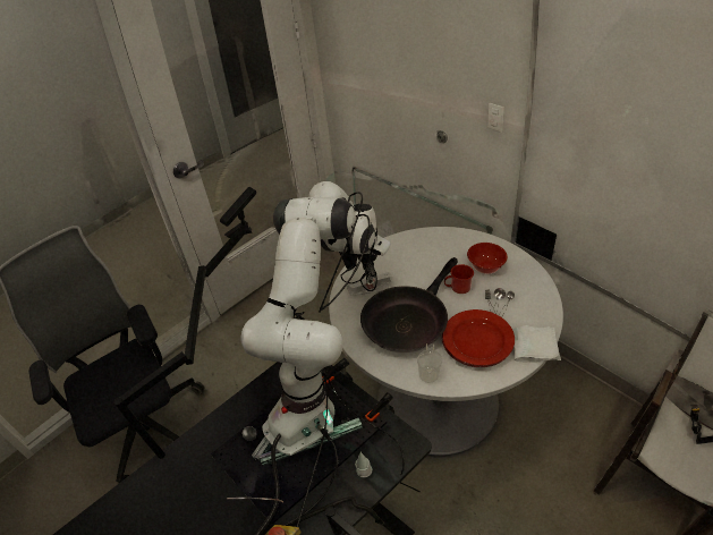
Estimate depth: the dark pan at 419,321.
Estimated at 5.8 feet.
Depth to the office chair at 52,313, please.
I'd say 6.1 feet.
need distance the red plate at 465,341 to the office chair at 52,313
Best guess: 5.7 feet.
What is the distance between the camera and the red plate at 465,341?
Estimated at 5.5 feet.
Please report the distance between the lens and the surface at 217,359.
The camera is 8.8 feet from the surface at 217,359.
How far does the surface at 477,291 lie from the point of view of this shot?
I'd estimate 6.2 feet.
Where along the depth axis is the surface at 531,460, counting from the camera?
The camera is 6.7 feet from the surface at 531,460.
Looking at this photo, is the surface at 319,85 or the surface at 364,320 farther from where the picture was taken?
The surface at 319,85 is more distant.
